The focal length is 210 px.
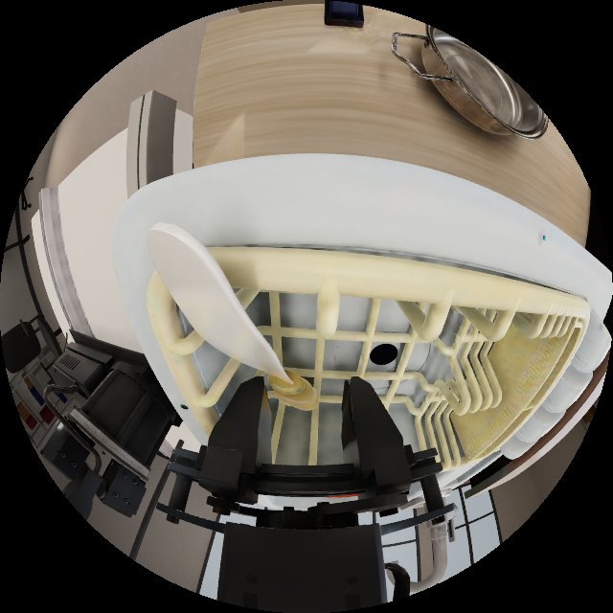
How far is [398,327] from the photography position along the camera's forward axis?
4.31 inches

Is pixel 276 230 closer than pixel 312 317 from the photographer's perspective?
Yes

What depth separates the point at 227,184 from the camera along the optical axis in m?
0.038

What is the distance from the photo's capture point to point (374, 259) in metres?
0.040

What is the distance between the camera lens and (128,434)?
0.347 feet

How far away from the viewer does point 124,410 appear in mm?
117

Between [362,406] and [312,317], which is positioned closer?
[362,406]

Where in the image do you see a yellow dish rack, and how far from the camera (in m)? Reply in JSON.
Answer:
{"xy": [514, 389], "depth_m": 0.067}

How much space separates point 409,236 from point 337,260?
0.017m

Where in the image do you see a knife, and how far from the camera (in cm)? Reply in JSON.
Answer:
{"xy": [176, 269], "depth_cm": 2.5}

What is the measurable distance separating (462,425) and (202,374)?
0.531 ft

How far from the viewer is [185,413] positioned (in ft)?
0.275

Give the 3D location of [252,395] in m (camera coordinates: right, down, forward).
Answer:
(-0.022, 0.036, 0.079)

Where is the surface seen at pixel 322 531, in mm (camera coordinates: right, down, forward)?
(3, 39, 21)

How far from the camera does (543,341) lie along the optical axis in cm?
5.3

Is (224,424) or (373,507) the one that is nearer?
(373,507)

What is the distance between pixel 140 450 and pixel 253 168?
215mm

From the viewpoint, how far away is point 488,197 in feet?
0.104

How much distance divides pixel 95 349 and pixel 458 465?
1.229 feet
